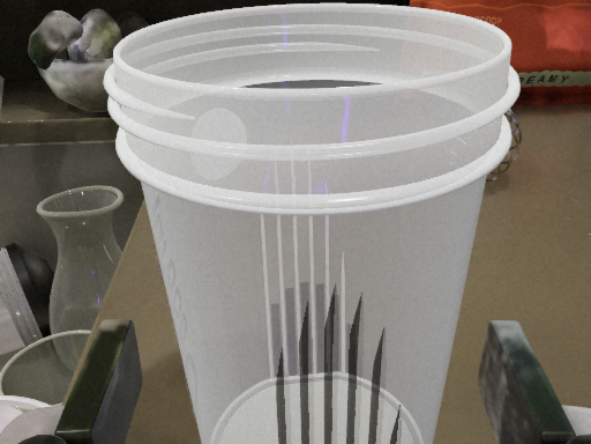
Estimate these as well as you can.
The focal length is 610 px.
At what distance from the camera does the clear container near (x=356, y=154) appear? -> 10.3 cm
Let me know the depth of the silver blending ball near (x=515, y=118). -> 37.0 cm
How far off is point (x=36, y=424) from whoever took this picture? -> 12.1 cm
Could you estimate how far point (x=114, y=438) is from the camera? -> 13.1 cm
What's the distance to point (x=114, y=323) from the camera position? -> 14.5 cm
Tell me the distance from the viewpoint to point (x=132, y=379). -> 14.6 cm
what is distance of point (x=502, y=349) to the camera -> 13.7 cm
